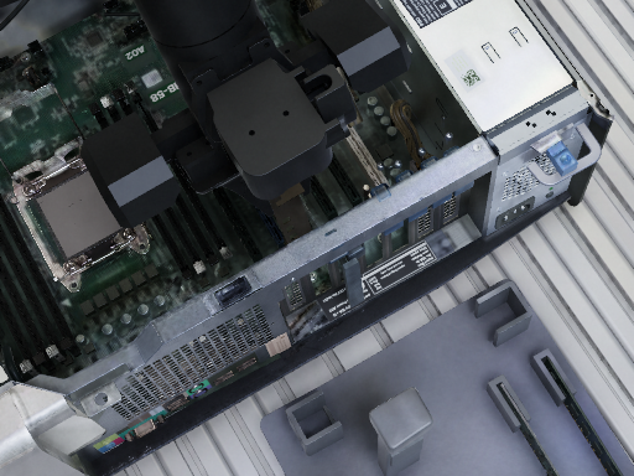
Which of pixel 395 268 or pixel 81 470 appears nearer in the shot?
pixel 81 470

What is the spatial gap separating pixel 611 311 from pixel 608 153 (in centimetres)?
12.2

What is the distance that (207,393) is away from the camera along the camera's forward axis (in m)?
0.864

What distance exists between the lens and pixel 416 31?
0.780 meters

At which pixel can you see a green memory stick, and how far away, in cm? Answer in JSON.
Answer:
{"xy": [545, 459], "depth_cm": 82.6}

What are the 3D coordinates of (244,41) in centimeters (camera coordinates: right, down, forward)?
(-3.7, -10.0, 63.7)

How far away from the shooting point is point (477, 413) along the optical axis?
2.832ft

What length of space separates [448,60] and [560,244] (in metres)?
0.199

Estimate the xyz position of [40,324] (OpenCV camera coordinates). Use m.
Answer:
(-0.196, 0.061, 0.885)

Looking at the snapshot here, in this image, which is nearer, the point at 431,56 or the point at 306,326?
the point at 431,56

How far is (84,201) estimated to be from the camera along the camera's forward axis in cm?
91.5

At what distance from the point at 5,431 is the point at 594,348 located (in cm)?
41.6

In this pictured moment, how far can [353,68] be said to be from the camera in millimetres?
680

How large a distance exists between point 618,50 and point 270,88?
1.335 feet

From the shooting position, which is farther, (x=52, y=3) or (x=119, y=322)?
(x=52, y=3)

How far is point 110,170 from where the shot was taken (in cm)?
67.4

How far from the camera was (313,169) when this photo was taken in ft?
2.118

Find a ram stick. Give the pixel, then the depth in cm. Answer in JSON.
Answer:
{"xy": [601, 450], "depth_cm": 82.9}

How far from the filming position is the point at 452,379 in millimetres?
872
